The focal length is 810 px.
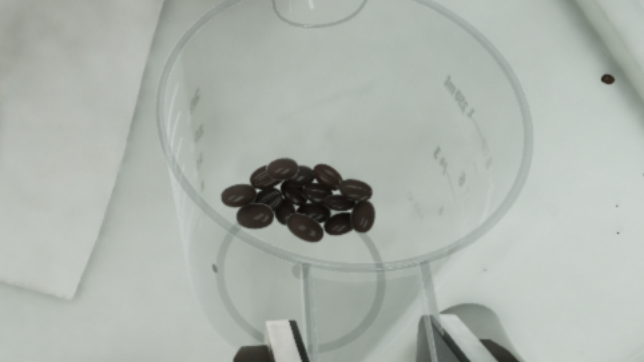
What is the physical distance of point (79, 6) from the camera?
0.304 meters

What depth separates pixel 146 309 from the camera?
37.7cm

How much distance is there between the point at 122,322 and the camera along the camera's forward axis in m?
0.377

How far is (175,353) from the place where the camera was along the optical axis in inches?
15.46

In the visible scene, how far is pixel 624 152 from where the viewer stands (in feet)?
1.349

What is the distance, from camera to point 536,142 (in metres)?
0.395

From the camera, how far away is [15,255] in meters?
0.340

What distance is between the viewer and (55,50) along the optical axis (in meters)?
0.309

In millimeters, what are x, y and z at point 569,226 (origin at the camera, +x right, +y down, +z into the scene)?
(118, 22, 422)

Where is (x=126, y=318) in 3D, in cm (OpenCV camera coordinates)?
(-9.3, 6.6, 37.6)

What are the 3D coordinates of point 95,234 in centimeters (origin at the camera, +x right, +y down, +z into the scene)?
(-10.0, 2.4, 34.6)

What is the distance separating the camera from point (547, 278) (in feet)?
1.420

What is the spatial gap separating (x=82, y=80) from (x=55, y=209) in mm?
60
